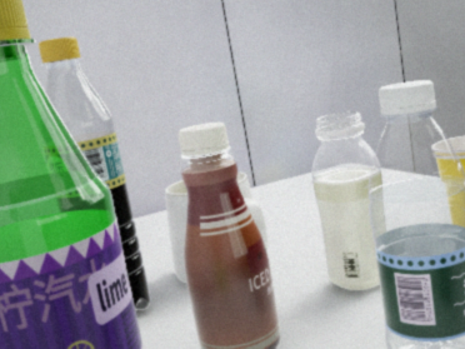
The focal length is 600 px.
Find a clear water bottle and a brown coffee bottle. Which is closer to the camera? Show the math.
Clear water bottle: pixel (434, 260), depth ≈ 34.0 cm
Brown coffee bottle: pixel (216, 284), depth ≈ 38.8 cm
Compare the depths: 34.0 < 38.8
Answer: clear water bottle
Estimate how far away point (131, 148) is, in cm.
89.1
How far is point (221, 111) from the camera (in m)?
0.95
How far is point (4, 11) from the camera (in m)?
0.20
